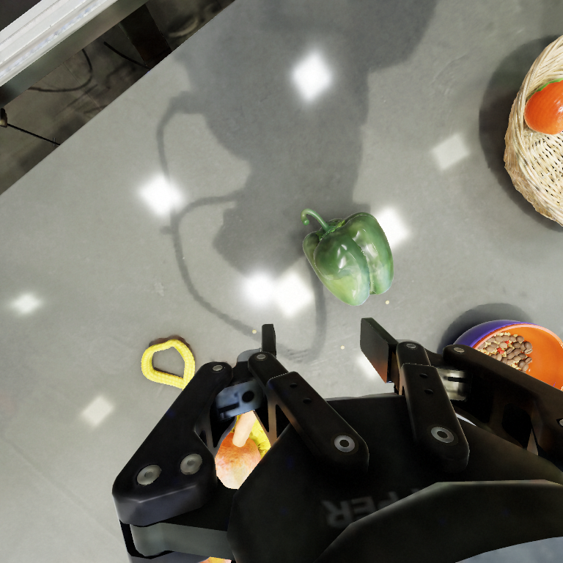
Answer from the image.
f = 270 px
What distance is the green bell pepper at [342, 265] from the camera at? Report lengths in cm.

approximately 24.2 cm

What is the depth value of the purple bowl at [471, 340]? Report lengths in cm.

approximately 31.2 cm

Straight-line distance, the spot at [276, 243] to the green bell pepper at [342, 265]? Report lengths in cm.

approximately 9.7 cm

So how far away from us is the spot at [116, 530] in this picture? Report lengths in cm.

approximately 37.9 cm

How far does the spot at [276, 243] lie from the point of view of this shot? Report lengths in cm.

approximately 31.1 cm

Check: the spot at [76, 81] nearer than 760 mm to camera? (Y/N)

N

